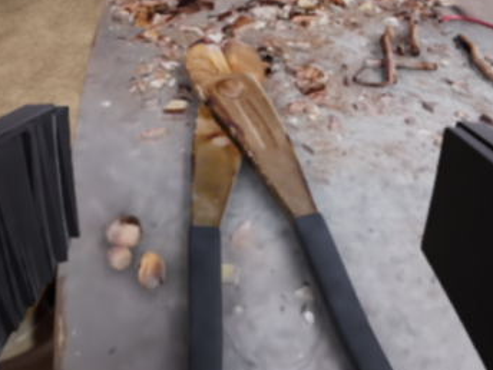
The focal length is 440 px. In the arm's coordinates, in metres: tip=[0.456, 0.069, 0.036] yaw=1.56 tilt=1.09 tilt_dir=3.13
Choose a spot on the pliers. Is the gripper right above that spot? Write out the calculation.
Pliers: pixel (232, 86)
Where the gripper would land: (245, 338)
Offset right in the image: about -0.012 m
Offset up in the image: about 0.118 m
Image right, in the arm's axes = (cos(yaw), sin(yaw)) = (cos(1.56), sin(1.56)) = (0.011, 1.000)
Image up, in the arm's axes = (-sin(yaw), cos(yaw)) = (-1.000, 0.011)
Move = offset right * image right + offset up * image up = -0.012 * (0.011, 1.000) + 0.118 * (-1.000, 0.011) = (-0.118, -0.011) m
Target = tip + move = (0.456, 0.069) + (-0.118, -0.011) = (0.338, 0.058) m
Distance to move = sqrt((-0.118)^2 + (-0.011)^2) = 0.119 m
Lined up (within 0.02 m)? 0.119 >= 0.02, so no
